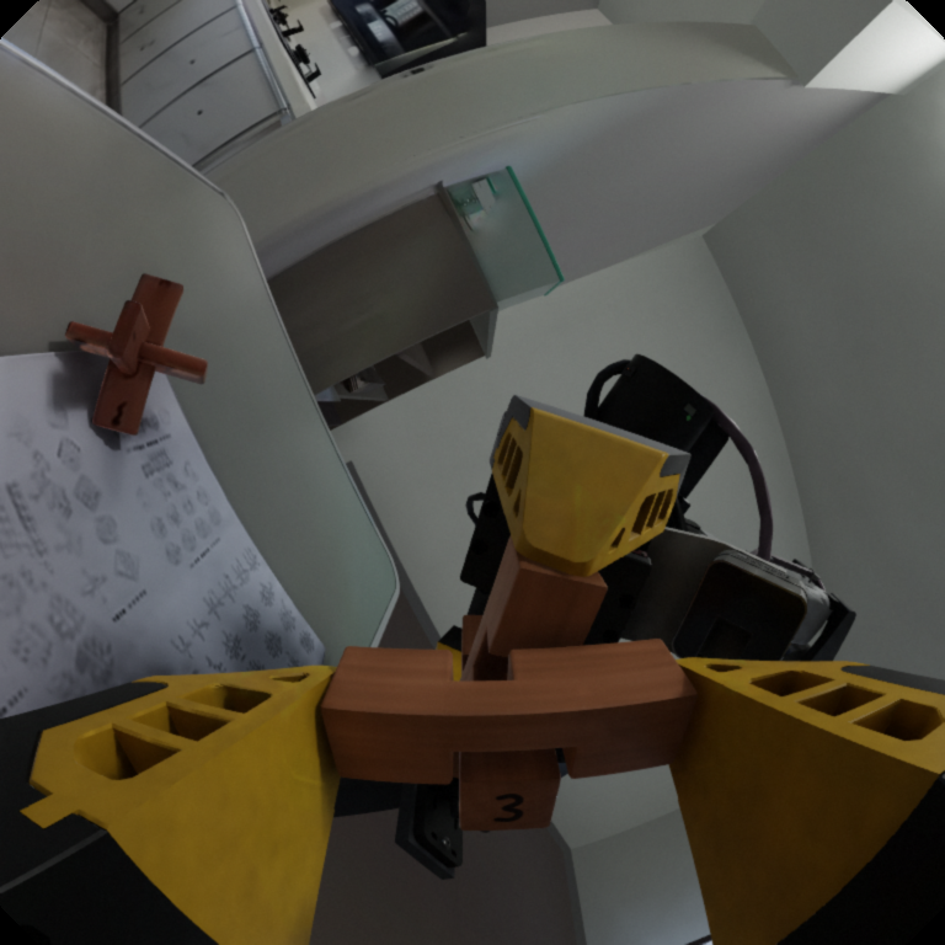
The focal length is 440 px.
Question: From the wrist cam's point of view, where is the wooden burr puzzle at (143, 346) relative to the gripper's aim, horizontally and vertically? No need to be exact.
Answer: left: 18 centimeters, up: 8 centimeters

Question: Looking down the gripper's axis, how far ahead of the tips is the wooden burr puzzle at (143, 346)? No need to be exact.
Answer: 12 centimeters

